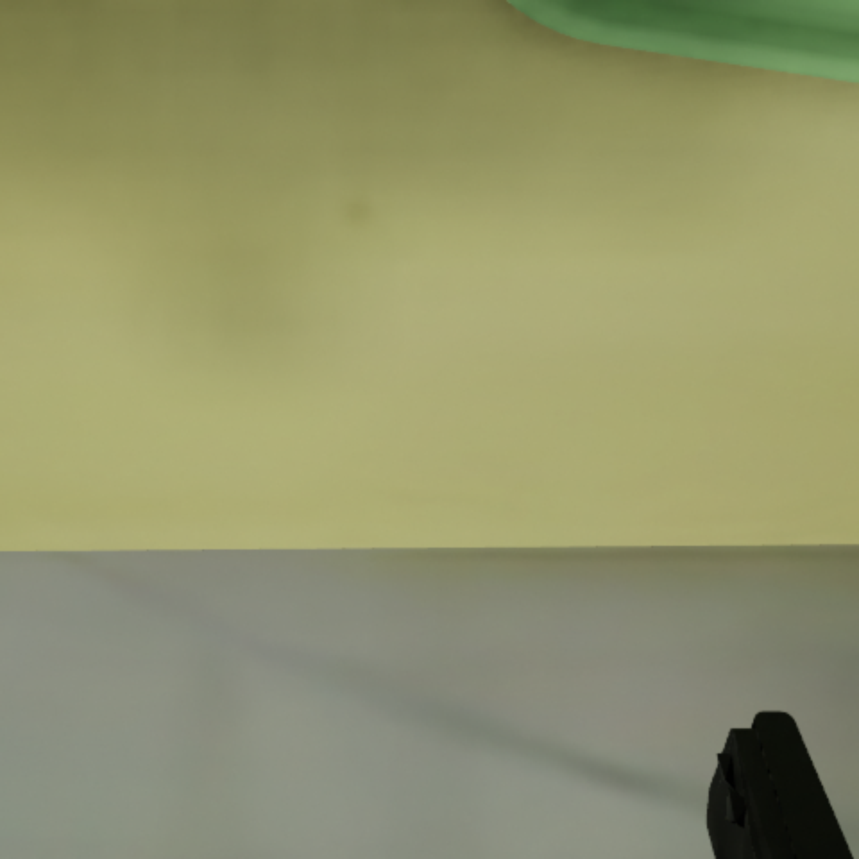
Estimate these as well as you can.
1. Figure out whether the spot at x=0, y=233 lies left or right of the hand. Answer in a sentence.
I'd say left.
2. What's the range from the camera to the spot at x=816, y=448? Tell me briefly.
Approximately 25.7 centimeters.
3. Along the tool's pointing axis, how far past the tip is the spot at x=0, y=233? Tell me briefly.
Still 12.0 centimeters.
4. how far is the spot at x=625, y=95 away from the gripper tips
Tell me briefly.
12.6 centimeters from the fingertips.
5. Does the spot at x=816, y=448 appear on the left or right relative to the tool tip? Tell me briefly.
Right for the spot at x=816, y=448.
